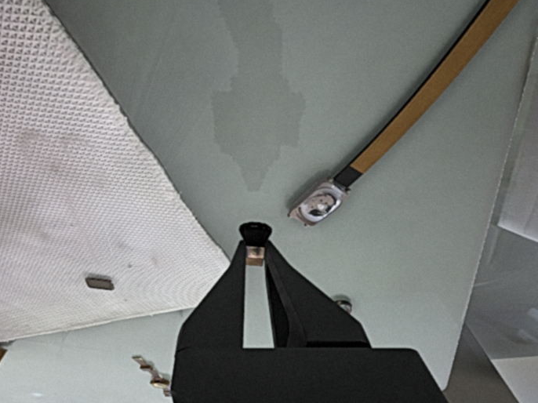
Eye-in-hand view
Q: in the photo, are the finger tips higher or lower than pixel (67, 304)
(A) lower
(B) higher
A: B
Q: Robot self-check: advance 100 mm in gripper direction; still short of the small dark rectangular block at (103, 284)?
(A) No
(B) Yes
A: A
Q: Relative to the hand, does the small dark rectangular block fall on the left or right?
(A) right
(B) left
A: B
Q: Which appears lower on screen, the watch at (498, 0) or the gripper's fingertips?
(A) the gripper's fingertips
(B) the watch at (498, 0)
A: A
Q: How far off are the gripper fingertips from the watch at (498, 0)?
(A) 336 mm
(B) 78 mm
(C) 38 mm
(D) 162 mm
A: D
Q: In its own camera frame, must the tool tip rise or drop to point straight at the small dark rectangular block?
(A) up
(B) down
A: B
